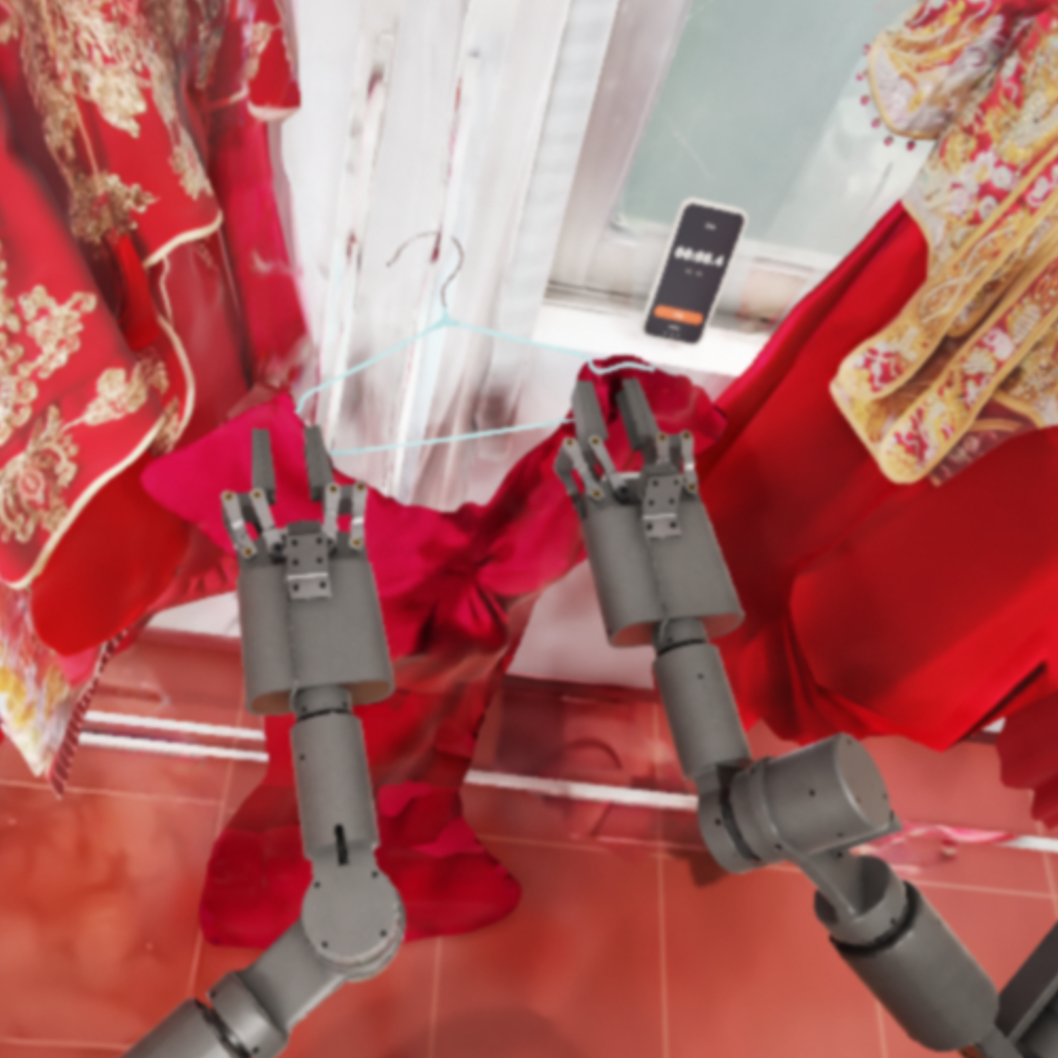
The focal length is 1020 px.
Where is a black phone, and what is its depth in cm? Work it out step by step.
Location: (680, 293)
Endpoints: (670, 342), (716, 203)
Apparent size = √((716 - 670)² + (342 - 203)²) = 146 px
Actual size ≈ 16.8 cm
Depth = focal length · actual size / apparent size = 1020 · 16.8 / 146 = 117.4 cm
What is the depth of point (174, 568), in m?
1.012
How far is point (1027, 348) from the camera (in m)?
0.752
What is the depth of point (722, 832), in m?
0.628
